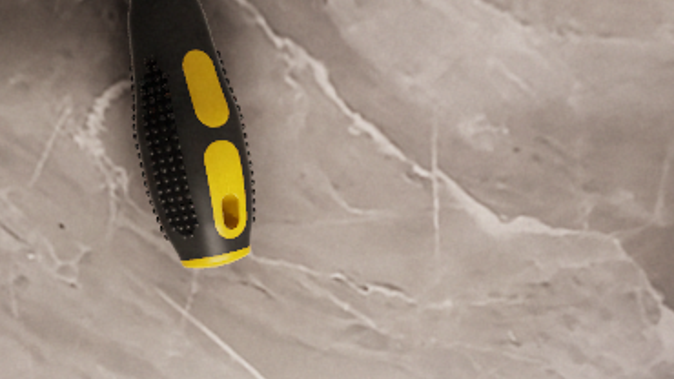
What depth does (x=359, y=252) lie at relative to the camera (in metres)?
0.193

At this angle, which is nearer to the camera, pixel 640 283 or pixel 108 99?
pixel 108 99

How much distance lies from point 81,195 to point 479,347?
119mm

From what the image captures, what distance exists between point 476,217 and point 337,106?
0.165 ft

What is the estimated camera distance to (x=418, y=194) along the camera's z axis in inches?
7.65

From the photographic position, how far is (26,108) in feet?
0.567

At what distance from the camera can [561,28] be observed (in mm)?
197

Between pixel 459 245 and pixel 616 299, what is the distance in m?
0.052

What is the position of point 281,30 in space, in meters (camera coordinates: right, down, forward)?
(-0.015, -0.041, 0.183)

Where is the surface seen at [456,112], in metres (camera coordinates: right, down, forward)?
(0.032, -0.021, 0.194)

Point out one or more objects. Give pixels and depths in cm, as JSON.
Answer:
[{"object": "black screwdriver", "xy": [195, 101], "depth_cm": 15.7}]

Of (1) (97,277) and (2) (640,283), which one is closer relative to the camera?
(1) (97,277)

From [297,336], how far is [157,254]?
4.5 cm

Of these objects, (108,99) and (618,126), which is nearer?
(108,99)

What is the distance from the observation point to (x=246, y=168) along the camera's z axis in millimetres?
165

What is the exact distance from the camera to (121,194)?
17.9 cm

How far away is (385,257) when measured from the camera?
19.4 centimetres

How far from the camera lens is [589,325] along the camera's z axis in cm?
20.8
